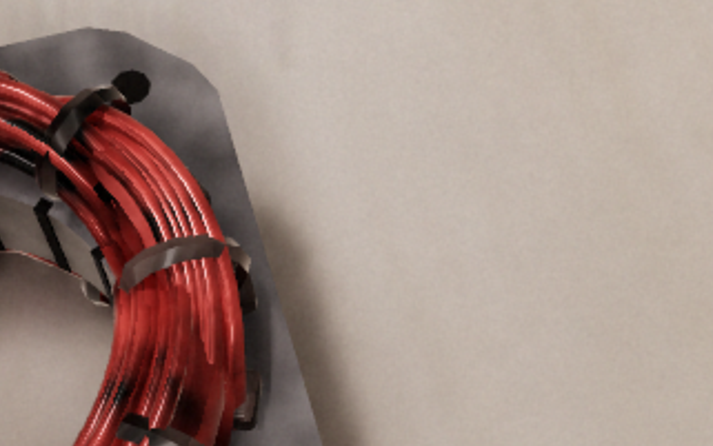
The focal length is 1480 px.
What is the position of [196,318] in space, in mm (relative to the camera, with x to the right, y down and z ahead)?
(-17, 10, 162)

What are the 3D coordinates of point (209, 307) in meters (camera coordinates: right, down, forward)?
(-0.016, 0.009, 0.162)

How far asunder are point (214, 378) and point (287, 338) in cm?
1.4

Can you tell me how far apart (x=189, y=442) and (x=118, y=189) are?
0.108ft

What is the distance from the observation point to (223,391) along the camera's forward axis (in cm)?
16.3

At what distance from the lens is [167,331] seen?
0.526 feet

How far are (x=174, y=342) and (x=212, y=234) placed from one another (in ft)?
0.045

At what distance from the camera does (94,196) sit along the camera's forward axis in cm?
17.0

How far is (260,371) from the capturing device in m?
0.171

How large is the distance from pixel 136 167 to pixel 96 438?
0.032 meters

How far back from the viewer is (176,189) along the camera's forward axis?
16.6 cm

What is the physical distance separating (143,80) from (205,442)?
2.00 inches

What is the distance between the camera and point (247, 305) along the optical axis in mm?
172

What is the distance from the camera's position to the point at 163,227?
0.165 meters

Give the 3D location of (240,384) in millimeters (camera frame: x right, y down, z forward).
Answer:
(-13, 18, 164)

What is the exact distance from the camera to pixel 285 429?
16.8 cm

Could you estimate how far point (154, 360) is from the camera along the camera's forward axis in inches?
6.22
